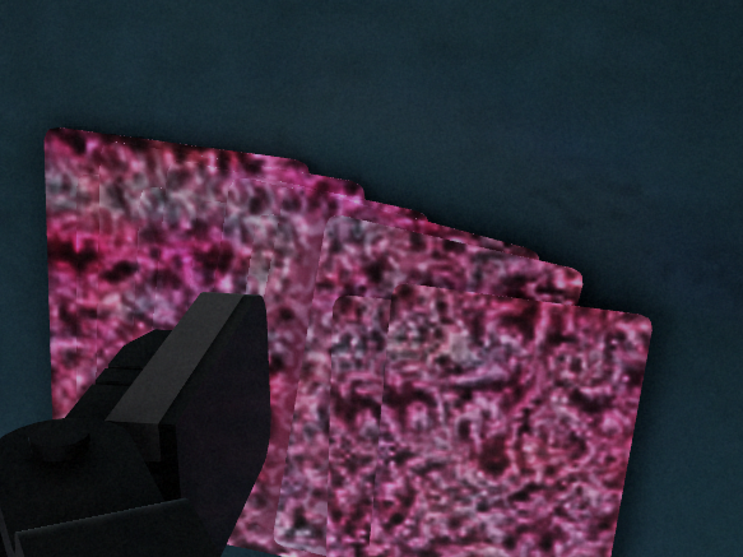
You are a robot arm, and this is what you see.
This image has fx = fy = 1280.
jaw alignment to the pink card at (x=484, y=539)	Left 0.6 inches, down 3.7 inches.
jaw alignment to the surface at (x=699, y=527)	Right 1.4 inches, down 3.8 inches.
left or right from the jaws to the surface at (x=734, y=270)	Right.
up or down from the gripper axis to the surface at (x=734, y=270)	Down.
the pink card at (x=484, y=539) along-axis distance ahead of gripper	4.6 inches.
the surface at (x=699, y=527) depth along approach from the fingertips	4.9 inches.
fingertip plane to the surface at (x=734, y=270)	4.9 inches.
